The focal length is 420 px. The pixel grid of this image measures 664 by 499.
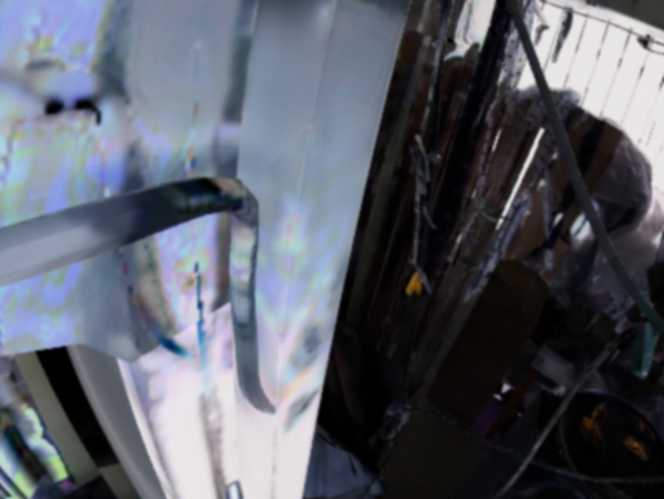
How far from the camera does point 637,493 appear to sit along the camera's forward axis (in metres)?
0.486

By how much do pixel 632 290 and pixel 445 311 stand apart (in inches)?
66.24

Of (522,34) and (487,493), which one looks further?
(487,493)

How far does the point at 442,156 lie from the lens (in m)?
1.631

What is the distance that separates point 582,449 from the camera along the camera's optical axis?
565mm

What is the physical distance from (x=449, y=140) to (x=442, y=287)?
689mm

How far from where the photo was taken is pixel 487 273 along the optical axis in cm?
169.7

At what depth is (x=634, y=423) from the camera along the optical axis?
61.2 cm

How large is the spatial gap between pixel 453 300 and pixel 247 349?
6.110 feet

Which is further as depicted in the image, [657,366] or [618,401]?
[618,401]

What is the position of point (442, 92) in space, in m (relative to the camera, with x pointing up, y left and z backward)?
(0.610, -0.411, -1.485)

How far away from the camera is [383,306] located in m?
2.037

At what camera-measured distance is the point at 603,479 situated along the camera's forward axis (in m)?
0.348

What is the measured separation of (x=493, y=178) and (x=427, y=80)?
47.7 cm

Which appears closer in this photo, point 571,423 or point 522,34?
point 522,34

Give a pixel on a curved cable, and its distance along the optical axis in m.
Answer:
(628,285), 0.284 m

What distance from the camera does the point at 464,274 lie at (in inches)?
70.85

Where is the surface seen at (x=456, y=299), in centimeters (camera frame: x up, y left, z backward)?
(-23.1, -58.3, -187.7)
